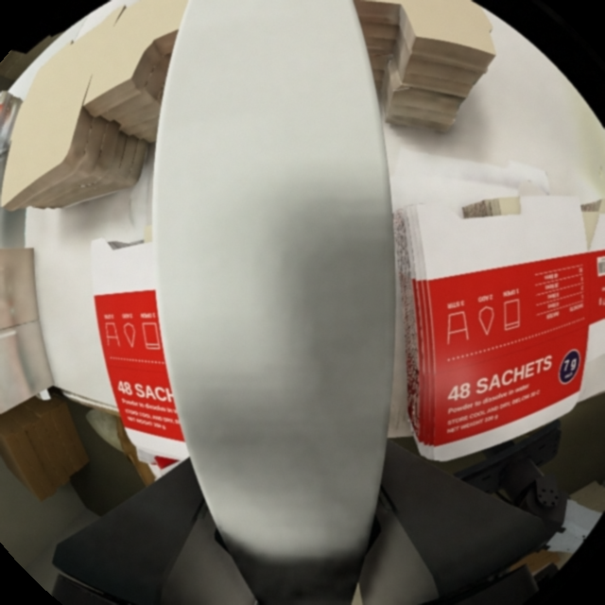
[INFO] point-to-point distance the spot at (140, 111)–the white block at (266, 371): 33.2 cm
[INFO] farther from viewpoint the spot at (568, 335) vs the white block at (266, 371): the spot at (568, 335)
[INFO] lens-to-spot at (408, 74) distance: 16.4 cm
